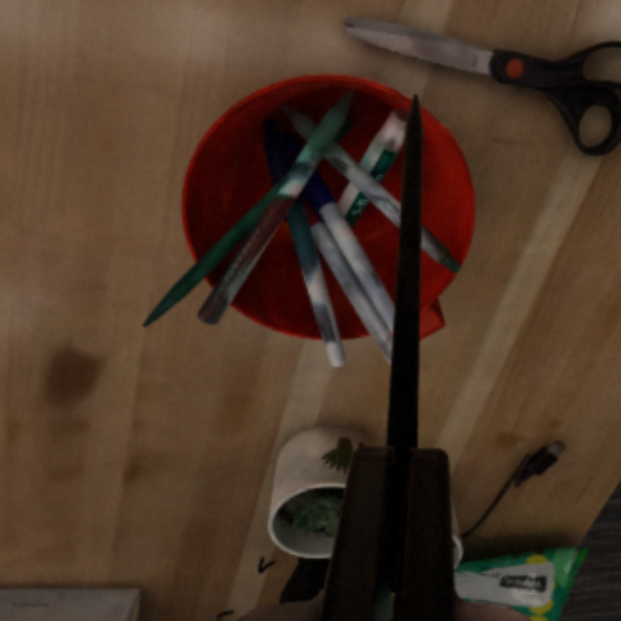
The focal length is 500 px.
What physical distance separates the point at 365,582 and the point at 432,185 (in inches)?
9.90

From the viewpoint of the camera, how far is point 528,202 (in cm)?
30.7

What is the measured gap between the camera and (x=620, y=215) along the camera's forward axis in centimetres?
30.6

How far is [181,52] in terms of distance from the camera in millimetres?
277

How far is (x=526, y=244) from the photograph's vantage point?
325 mm

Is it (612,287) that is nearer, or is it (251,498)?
(612,287)

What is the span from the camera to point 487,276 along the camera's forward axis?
34.3 centimetres

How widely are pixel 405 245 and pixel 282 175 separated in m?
0.163

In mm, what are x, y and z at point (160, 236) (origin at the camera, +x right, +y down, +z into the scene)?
(-84, -55, 343)

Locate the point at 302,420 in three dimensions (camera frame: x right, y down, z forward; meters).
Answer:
(0.007, 0.076, 0.429)

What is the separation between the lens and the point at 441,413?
420 millimetres

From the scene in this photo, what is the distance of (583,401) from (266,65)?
0.366 meters

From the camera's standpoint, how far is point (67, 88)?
11.61 inches

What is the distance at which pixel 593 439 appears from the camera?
43.3 cm

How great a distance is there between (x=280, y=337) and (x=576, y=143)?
0.245m
